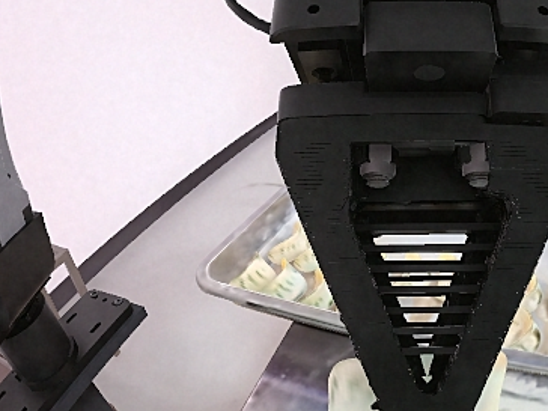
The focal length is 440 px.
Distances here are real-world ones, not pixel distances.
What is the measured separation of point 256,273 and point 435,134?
1.141 ft

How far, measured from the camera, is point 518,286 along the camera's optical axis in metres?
0.08

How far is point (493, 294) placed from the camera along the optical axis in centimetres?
8.5

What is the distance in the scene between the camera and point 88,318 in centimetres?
40.2

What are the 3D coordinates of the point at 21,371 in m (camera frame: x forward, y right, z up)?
(0.319, -0.223, -0.131)

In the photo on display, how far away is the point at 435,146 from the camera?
88mm

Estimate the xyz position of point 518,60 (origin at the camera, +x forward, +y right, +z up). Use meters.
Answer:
(0.082, 0.052, 0.033)

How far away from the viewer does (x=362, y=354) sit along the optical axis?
93 millimetres

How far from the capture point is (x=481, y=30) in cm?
7.2

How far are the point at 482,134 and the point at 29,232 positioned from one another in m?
0.31

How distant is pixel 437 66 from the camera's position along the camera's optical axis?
0.260 ft

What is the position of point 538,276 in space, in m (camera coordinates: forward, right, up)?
(0.365, 0.252, -0.067)

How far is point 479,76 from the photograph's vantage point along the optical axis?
8.0cm

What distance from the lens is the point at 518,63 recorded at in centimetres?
8.2

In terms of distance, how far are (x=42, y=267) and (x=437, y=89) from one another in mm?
318
